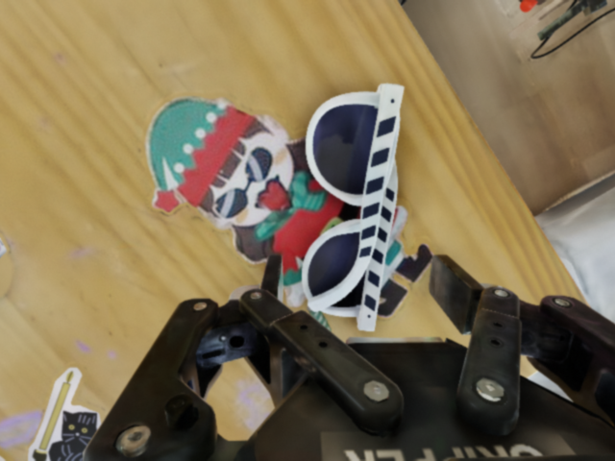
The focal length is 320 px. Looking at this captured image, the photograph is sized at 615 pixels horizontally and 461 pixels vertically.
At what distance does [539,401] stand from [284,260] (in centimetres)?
12.6

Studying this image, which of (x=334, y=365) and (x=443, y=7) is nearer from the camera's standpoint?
(x=334, y=365)

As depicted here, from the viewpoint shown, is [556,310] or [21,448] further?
[21,448]

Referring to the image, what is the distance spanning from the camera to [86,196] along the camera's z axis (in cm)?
16.8

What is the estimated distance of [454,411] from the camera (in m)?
0.070

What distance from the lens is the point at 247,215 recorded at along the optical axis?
17.2 centimetres

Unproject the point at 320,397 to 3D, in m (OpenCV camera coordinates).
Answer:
(0.003, 0.039, 0.074)

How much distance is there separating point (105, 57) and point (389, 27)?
14.3 cm

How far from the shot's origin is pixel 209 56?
0.160m

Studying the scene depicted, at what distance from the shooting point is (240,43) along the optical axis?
0.159 m

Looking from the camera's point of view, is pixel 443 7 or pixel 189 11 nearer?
pixel 189 11

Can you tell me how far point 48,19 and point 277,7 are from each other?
0.363 ft

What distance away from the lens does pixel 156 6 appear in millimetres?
155

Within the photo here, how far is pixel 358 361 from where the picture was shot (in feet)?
0.251

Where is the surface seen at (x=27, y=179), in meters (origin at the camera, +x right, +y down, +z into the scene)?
(-0.145, -0.027, 0.166)

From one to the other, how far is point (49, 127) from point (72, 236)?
0.186 ft

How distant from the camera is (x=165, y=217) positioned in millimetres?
171

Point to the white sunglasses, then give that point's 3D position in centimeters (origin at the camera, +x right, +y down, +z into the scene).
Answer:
(354,179), at (2.4, -2.6, 16.1)
